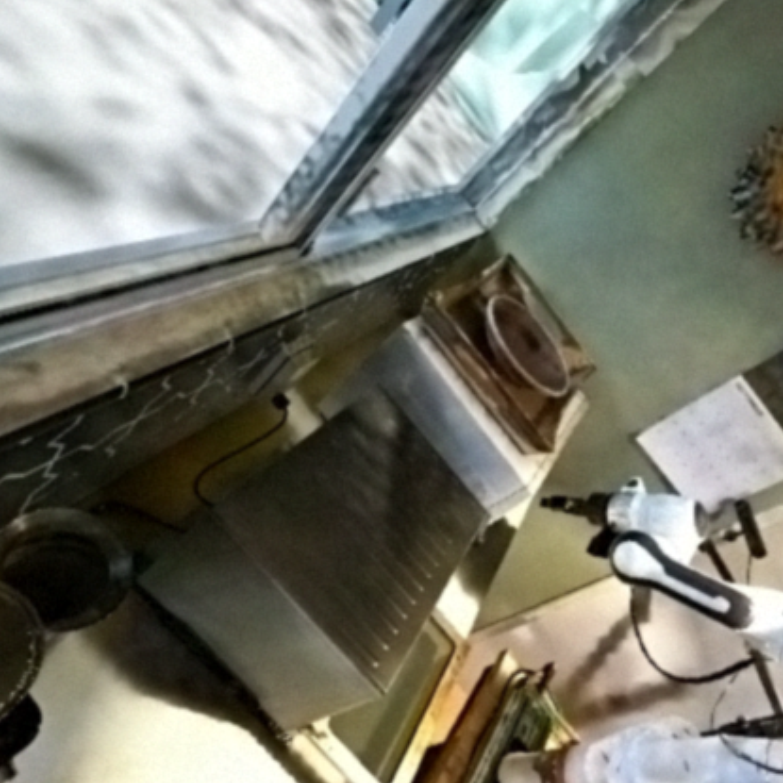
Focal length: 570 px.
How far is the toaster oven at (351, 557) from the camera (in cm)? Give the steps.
Real size ≈ 47.6 cm
Edge pixels: (222, 683), (448, 464)
Apparent size = √((448 − 222)² + (683 − 464)²) = 315 px
Distance from the camera = focal length × real size ÷ apparent size = 570 × 47.6 ÷ 315 = 86.1 cm
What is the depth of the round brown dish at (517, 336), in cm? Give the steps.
Real size ≈ 24.3 cm
Edge pixels: (488, 300), (560, 396)
Apparent size = √((560 − 488)² + (396 − 300)²) = 120 px
Distance from the camera = focal length × real size ÷ apparent size = 570 × 24.3 ÷ 120 = 115.4 cm
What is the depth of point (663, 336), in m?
1.446
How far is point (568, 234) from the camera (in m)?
1.422
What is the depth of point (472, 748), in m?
1.266
